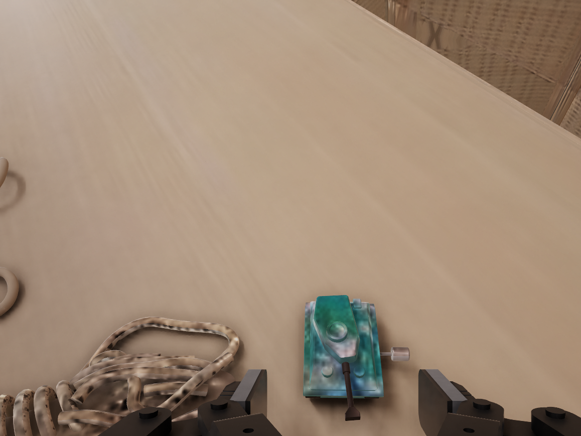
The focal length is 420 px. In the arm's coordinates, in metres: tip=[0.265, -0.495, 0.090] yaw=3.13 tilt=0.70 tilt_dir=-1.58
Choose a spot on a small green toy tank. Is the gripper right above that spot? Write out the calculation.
Small green toy tank: pixel (353, 372)
Spot straight below the gripper: (340, 421)
Offset right in the picture ≈ 0.006 m
Offset up in the picture ≈ 0.014 m
Picture right, in the arm's axes = (cos(yaw), sin(yaw)) = (cos(3.13), sin(3.13)) = (-1.000, 0.012)
Picture up, in the arm's axes = (-sin(yaw), cos(yaw)) = (-0.012, -1.000)
Move = offset right × picture right + offset up × picture up = 0.006 × (-1.000, 0.012) + 0.014 × (-0.012, -1.000) = (-0.006, -0.014) m
Goal = tip + move = (0.265, -0.495) + (-0.006, -0.014) = (0.259, -0.509) m
Length of the move = √((-0.006)² + (-0.014)²) = 0.015 m
Lined up (within 0.02 m)? 0.015 < 0.02, so yes
